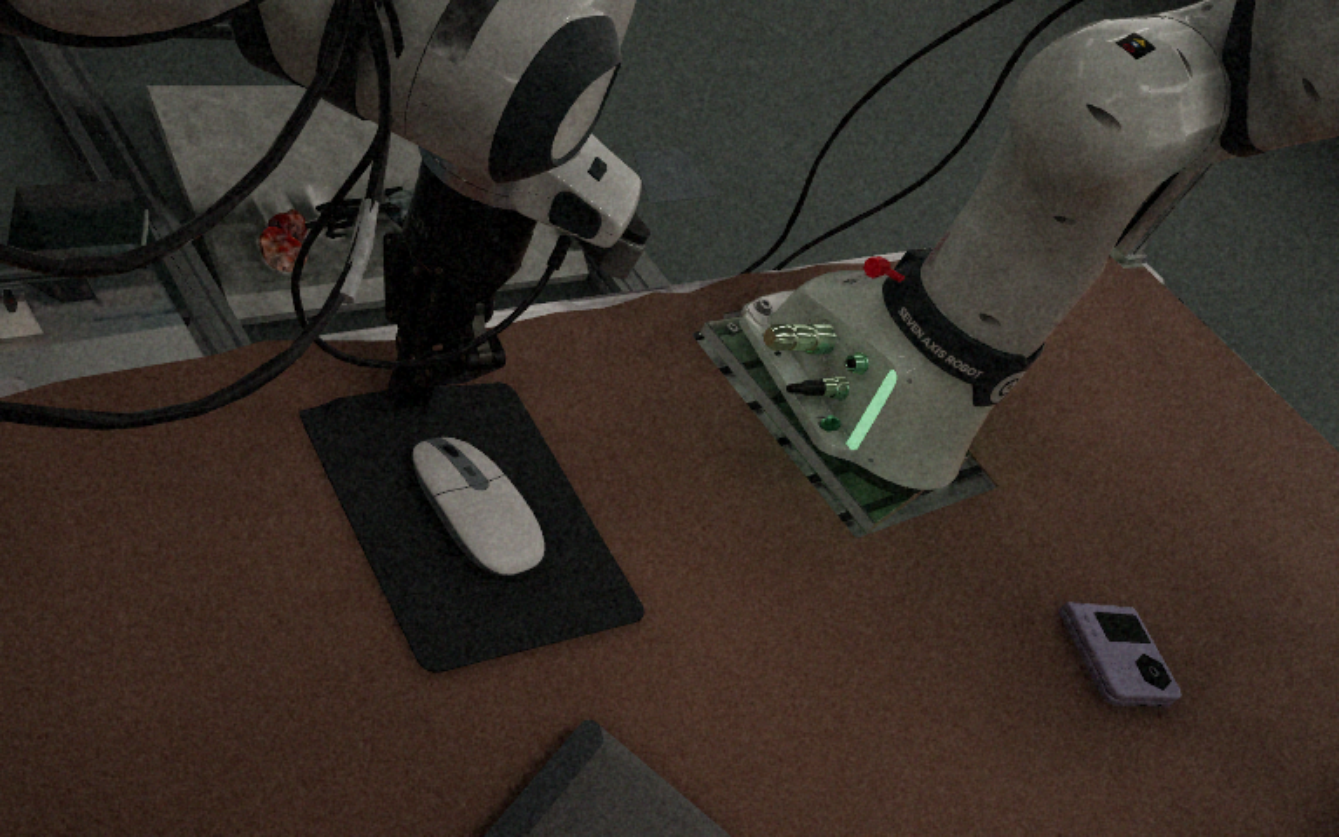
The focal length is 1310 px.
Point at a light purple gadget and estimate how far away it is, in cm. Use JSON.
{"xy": [1116, 632], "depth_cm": 103.2}
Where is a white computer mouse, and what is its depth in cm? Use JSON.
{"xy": [466, 511], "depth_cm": 80.8}
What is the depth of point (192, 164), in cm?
204.8
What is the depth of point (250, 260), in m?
1.96
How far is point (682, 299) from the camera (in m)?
1.11
